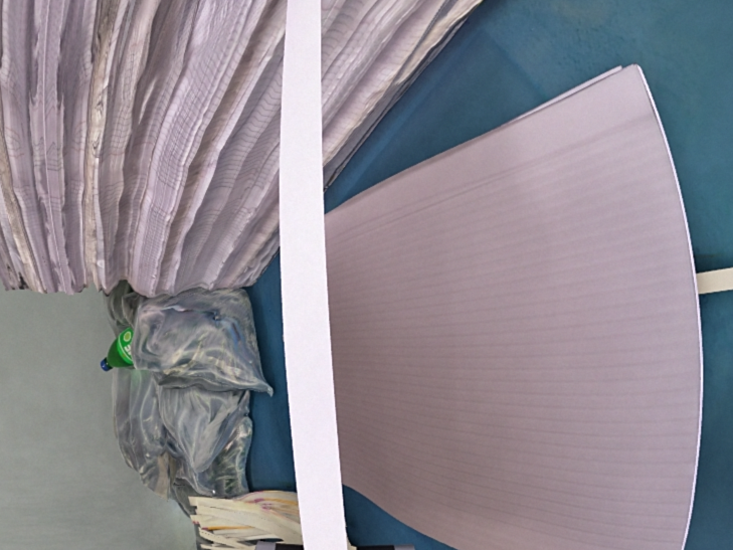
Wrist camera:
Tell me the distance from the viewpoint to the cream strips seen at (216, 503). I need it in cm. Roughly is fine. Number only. 70
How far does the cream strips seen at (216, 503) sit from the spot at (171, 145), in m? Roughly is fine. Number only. 0.71
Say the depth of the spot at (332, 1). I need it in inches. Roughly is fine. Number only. 10
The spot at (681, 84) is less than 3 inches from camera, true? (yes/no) no
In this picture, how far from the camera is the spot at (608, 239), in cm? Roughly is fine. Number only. 19
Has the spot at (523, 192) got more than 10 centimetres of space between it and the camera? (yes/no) yes
